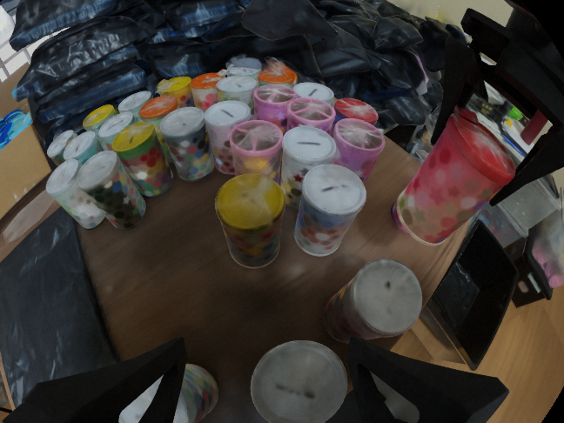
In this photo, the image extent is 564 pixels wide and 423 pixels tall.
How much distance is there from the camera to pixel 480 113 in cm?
74.1

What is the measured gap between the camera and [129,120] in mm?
277

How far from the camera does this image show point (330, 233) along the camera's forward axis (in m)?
0.232

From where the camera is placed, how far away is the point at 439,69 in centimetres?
50.3

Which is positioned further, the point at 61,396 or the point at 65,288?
the point at 65,288

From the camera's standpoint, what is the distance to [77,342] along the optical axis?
0.572 ft

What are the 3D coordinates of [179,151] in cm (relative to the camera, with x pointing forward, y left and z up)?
(28.1, 13.2, 8.0)

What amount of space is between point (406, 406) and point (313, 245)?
0.811 metres

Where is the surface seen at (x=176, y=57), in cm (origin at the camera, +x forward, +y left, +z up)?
(35.9, 19.6, 30.3)

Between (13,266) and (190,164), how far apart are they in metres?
0.383

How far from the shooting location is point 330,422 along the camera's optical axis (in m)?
0.523

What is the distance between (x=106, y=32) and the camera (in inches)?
9.33

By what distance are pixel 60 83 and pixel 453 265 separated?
1.266 m

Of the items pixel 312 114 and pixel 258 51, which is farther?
pixel 258 51

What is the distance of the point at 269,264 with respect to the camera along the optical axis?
0.883 feet

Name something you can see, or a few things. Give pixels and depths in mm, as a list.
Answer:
- yellow lidded jar (244,247): 219 mm
- white lidded blue jar (320,241): 248 mm
- filled mailer (219,3): 336 mm
- red lidded jar (453,186): 128 mm

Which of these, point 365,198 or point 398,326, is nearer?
point 398,326

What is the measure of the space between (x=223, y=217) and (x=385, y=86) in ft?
1.517
